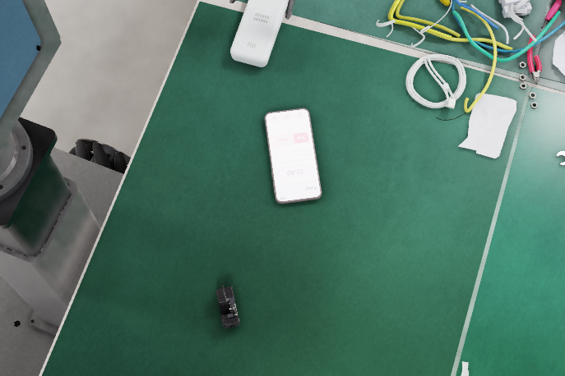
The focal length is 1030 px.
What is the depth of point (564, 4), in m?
1.883
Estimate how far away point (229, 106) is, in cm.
178.2
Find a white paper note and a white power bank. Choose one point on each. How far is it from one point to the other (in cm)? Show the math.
White paper note: pixel (489, 126), depth: about 177.7 cm
White power bank: pixel (247, 50), depth: about 179.2 cm
Difference in the image plane: about 44.2 cm
Depth difference = 179.2 - 177.7 = 1.5 cm
Straight-line distance = sqrt(difference in the image plane^2 + depth difference^2) = sqrt(44.2^2 + 1.5^2) = 44.2 cm
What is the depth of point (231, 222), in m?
1.699
